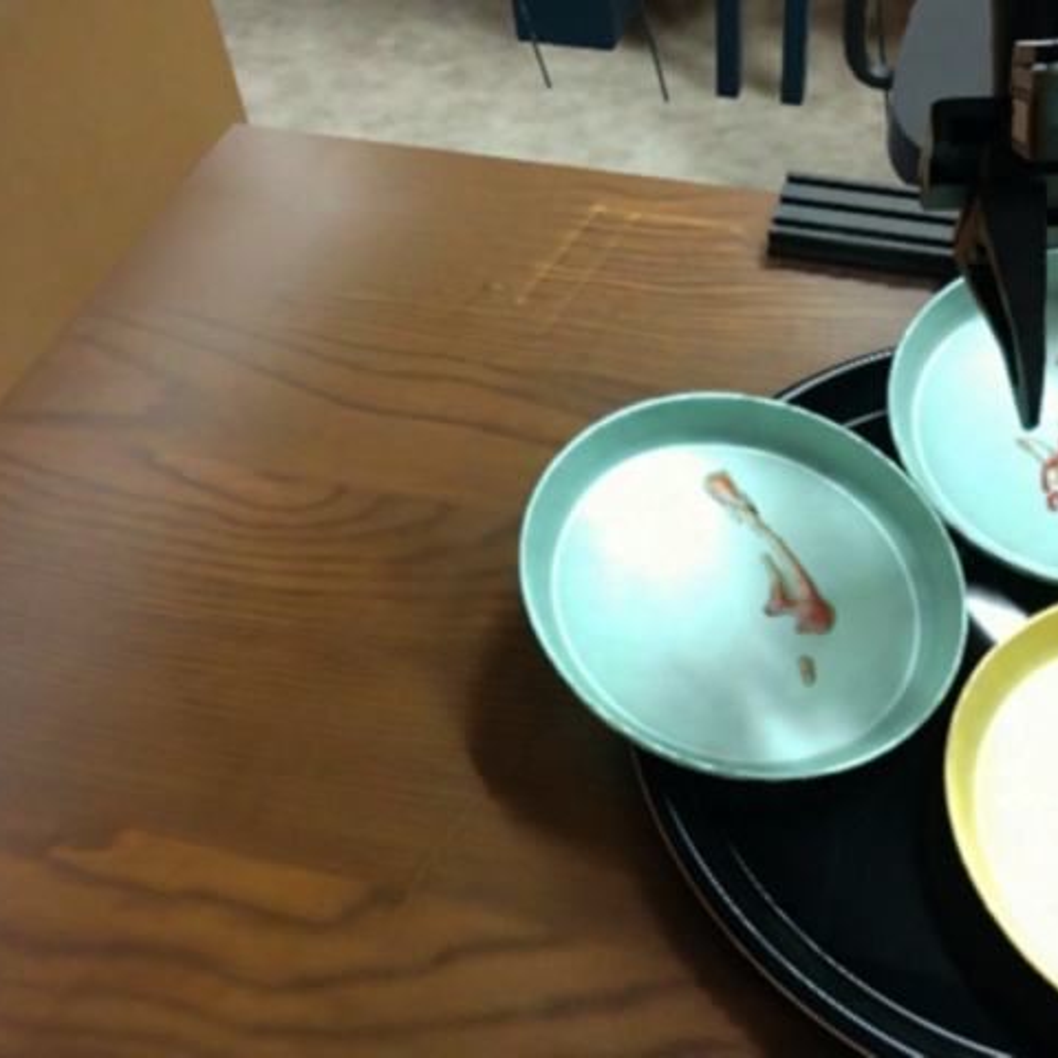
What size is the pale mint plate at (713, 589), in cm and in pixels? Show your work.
True size ≈ 18.5 cm
Edge pixels: (522, 587), (965, 587)
Size in the image = 965 - 522 = 443 px
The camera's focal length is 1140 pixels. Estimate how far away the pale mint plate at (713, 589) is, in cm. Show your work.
Distance = focal length × true size / size in the image = 1140 × 18.5 / 443 = 47.6 cm
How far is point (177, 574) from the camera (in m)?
0.513
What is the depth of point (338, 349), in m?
0.603
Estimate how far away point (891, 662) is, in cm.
46.8
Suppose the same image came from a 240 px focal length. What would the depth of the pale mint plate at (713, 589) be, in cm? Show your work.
Distance = focal length × true size / size in the image = 240 × 18.5 / 443 = 10.0 cm
